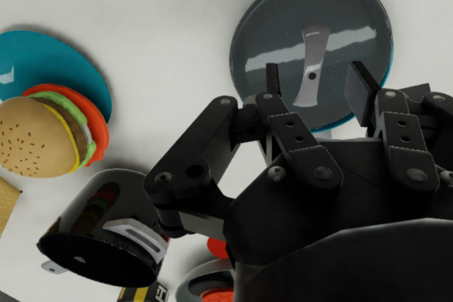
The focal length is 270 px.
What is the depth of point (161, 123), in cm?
25.9
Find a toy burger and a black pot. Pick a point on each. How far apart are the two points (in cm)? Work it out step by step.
Toy burger: pixel (50, 147), depth ≈ 19.9 cm
Black pot: pixel (96, 246), depth ≈ 30.8 cm
Offset in the image plane ≈ 12.2 cm
Depth offset = 30.8 − 19.9 = 10.9 cm
Distance = √(offset in the image plane² + depth offset²) = √(12.2² + 10.9²) = 16.4 cm
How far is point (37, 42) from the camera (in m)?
0.210
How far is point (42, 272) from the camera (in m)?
0.457
